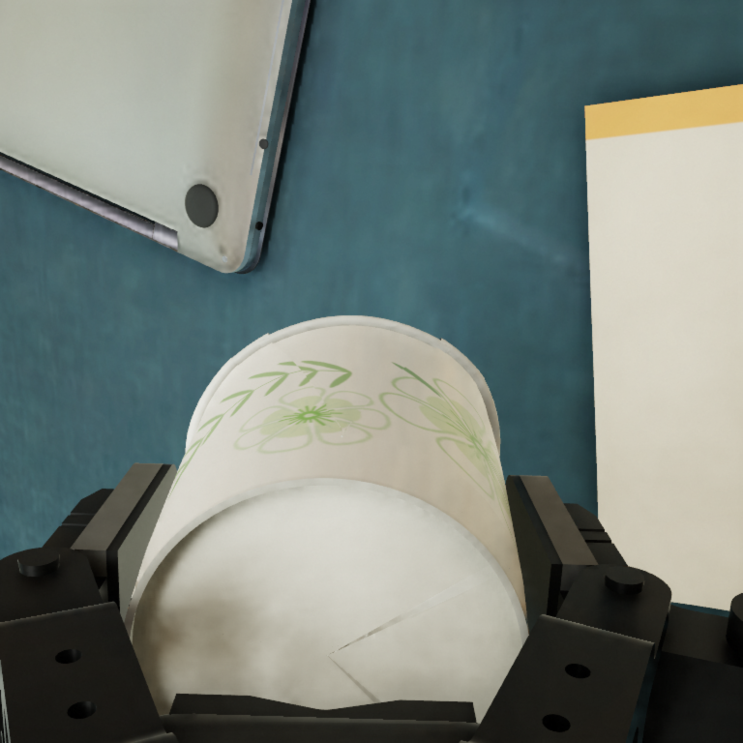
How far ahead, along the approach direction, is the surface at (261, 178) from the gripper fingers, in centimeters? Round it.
18 cm
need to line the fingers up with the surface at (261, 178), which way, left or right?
left
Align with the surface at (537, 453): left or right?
right
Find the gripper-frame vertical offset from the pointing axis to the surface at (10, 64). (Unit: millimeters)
98 mm up
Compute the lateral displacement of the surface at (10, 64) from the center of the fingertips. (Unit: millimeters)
146 mm left
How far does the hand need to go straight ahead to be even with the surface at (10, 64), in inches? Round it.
10 in
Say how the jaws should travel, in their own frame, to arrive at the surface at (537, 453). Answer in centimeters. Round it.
6 cm right / 3 cm down / 13 cm forward
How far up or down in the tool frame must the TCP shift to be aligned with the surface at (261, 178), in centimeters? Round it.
5 cm up
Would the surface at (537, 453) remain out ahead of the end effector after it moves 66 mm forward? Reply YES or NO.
YES
